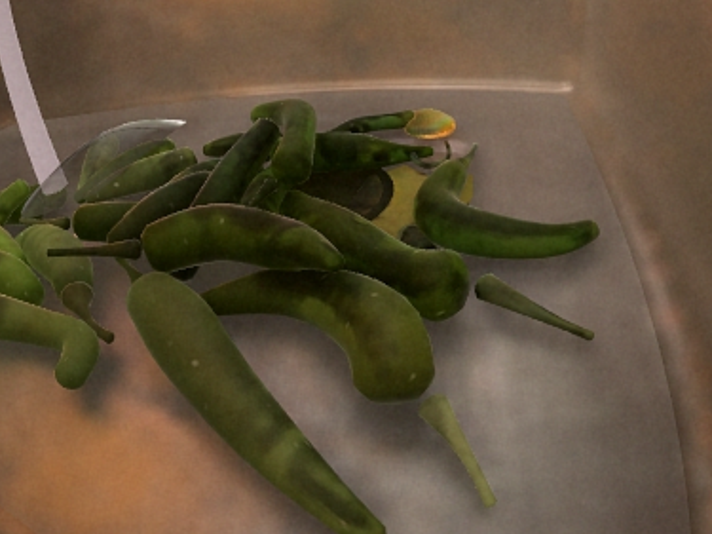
Input: Which is closer: the curved green pepper at pixel 73,363, the surface at 367,173?
Output: the curved green pepper at pixel 73,363
Input: For this image, determine the depth of the hooked green pepper at pixel 441,217.
Output: 159 mm
Input: How far is the surface at 652,502 located from the curved green pepper at pixel 73,363?
Output: 153 mm
Input: How far away from the viewer does the surface at 118,447 sit?
Output: 107 mm
Input: Which is closest to the camera between the surface at 223,244 and the surface at 116,420?
Output: the surface at 116,420
Input: How far is it from the bent green pepper at pixel 344,303 over to the hooked green pepper at pixel 441,217?
Output: 56 mm
Input: Depth estimate for the bent green pepper at pixel 344,303, please.
Output: 121 mm
